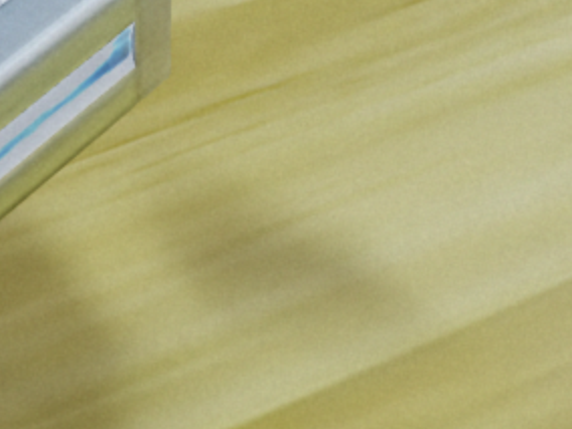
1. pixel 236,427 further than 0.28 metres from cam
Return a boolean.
True
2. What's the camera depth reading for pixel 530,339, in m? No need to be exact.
0.49
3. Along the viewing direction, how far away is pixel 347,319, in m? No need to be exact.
0.49
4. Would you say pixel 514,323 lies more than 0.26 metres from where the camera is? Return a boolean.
True
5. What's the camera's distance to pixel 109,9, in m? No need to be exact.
0.34
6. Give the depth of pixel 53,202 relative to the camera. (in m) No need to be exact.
0.53
